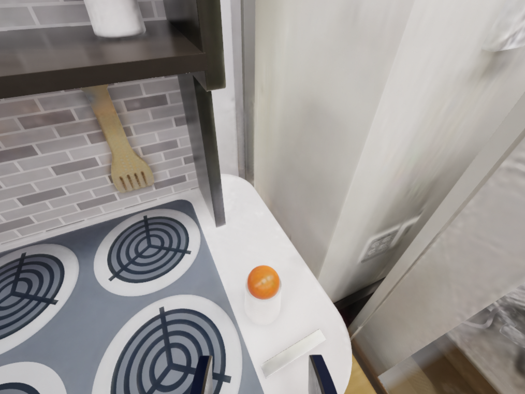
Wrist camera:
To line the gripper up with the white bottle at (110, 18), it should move 97 mm left and 210 mm up.
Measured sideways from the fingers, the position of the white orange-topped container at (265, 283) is 5 mm right.
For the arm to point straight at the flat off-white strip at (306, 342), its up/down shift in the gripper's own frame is 35 mm down.
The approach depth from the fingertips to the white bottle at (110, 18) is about 27 mm.
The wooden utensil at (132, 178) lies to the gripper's left.
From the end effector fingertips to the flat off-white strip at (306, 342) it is 92 mm.
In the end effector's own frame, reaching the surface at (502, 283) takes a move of 374 mm right, 53 mm down and 238 mm forward.
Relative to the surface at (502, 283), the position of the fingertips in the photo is lower.
